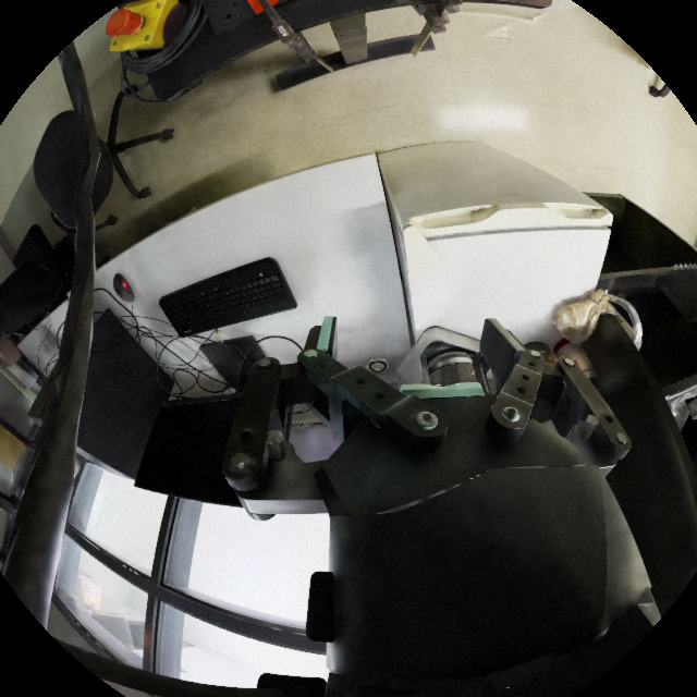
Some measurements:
Between pixel 595,459 and pixel 433,130, the greater distance from the camera belongs to pixel 433,130.
Between the crumpled brown bag at 571,325 and the mini fridge at 441,172, the greater distance from the camera belongs to the mini fridge.
Between pixel 150,329 and pixel 619,493, the greater distance from the camera belongs to pixel 150,329.
Between pixel 359,472 and pixel 305,99, the greater distance from the camera belongs to pixel 305,99.
Between the black keyboard at 207,304 and pixel 535,309, the greater distance from the camera belongs to the black keyboard at 207,304.
The direct distance between the black keyboard at 207,304 and the mini fridge at 441,172 works out to 29.3 inches.
The straight-line distance between pixel 595,459 and the crumpled brown bag at 571,325 is 25.5 inches.
